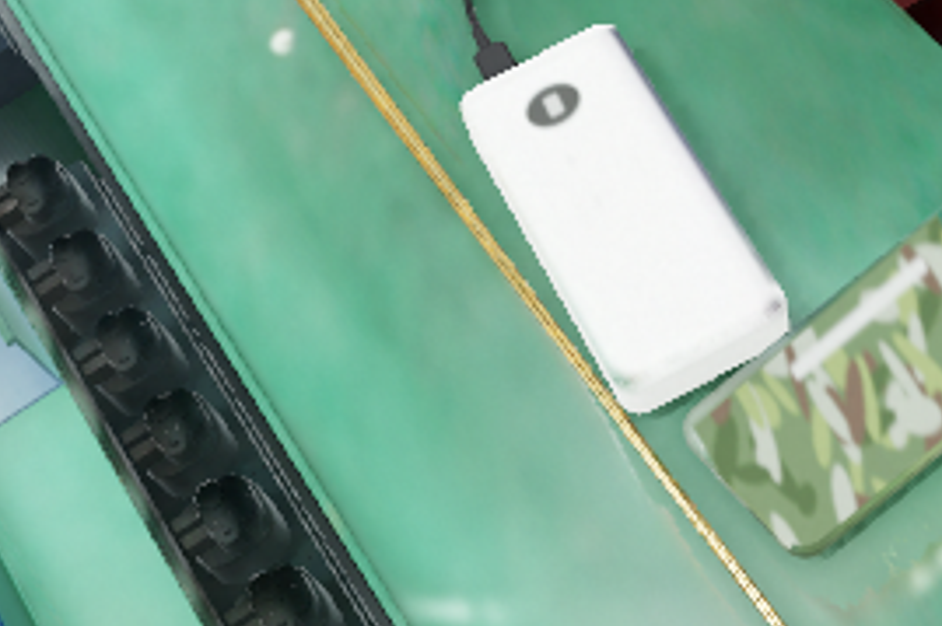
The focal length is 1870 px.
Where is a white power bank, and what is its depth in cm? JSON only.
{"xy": [562, 113], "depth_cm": 75.5}
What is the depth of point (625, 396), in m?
0.716
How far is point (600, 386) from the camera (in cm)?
73.1
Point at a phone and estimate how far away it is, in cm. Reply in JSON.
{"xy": [842, 414], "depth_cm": 70.4}
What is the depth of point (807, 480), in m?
0.697
